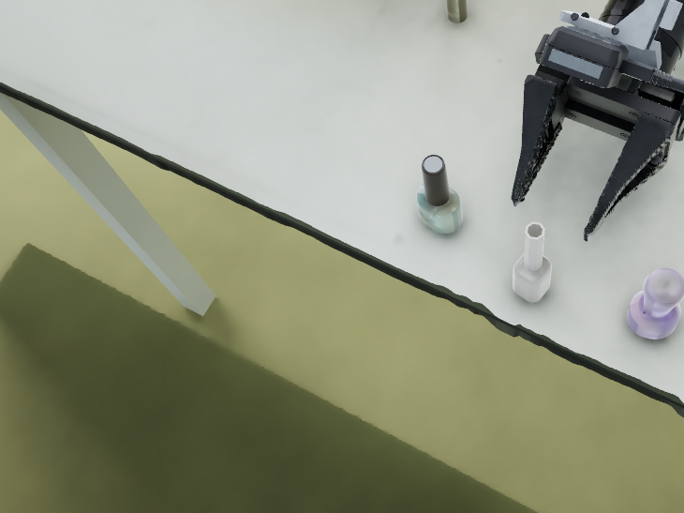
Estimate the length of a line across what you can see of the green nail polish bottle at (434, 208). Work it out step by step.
Actual size ~ 3.1 cm
Edges: (417, 208), (461, 208)
Size in the image = 461 - 417 = 44 px
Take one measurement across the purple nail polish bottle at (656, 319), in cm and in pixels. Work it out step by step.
Actual size ~ 3.2 cm
Edges: (628, 309), (676, 326)
Size in the image = sqrt((676 - 628)**2 + (326 - 309)**2) = 51 px
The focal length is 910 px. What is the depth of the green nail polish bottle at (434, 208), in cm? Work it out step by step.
Distance = focal length * actual size / size in the image = 910 * 3.1 / 44 = 64.1 cm
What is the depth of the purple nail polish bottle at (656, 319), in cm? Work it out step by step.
Distance = focal length * actual size / size in the image = 910 * 3.2 / 51 = 57.1 cm
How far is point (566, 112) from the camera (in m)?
0.614
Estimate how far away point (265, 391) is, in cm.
141.8
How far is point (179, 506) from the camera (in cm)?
137.2
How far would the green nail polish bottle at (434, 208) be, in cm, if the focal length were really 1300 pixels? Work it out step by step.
Distance = focal length * actual size / size in the image = 1300 * 3.1 / 44 = 91.6 cm
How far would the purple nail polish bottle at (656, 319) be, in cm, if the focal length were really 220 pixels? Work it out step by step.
Distance = focal length * actual size / size in the image = 220 * 3.2 / 51 = 13.8 cm
